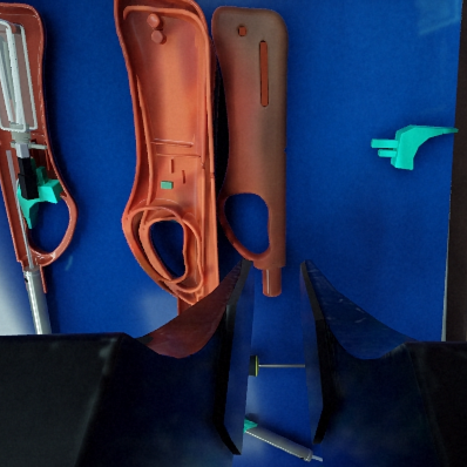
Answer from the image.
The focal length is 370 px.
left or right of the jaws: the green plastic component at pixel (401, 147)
Right
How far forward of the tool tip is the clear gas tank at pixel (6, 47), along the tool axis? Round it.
~4 in
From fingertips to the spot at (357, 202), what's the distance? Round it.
~3 in
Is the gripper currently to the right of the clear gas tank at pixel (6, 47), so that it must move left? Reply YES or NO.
YES
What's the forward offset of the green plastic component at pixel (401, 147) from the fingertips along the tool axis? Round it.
~3 in
